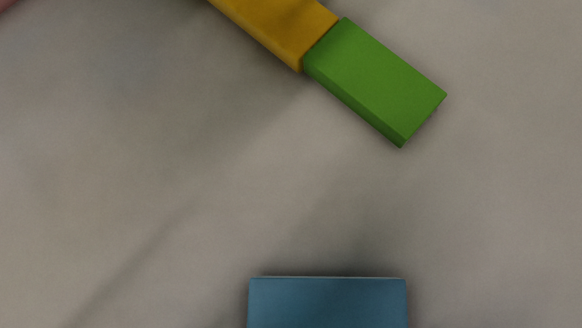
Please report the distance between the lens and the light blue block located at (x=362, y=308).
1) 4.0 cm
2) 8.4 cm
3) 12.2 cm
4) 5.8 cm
3
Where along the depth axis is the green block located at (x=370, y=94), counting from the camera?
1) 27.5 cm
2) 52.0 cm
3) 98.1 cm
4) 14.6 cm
4
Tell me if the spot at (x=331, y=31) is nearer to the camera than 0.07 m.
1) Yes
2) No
2
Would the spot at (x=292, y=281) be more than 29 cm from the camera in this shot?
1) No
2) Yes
1
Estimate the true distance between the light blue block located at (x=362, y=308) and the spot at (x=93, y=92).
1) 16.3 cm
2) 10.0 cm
1
